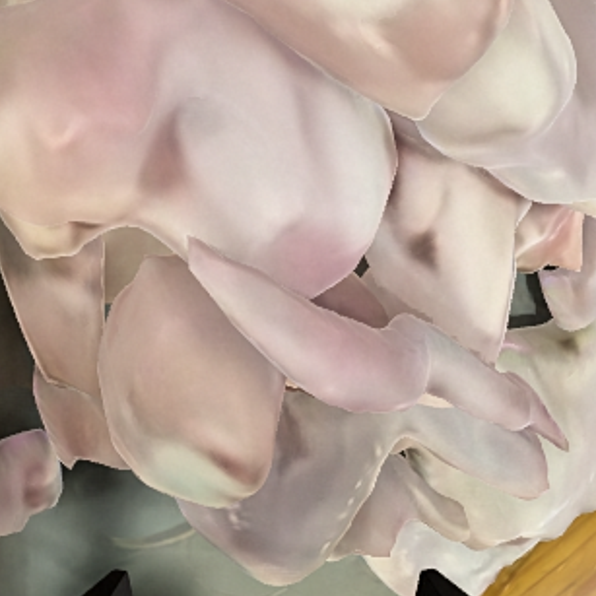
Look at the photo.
> At what distance from the camera does pixel (515, 381) appear? Answer in cm.
11.7 cm.
> What depth would a depth sensor at the camera report for pixel (299, 305)? Answer in cm.
8.5 cm.
> From this vantage point, how far off is pixel (259, 131)? Answer in cm.
8.5 cm.
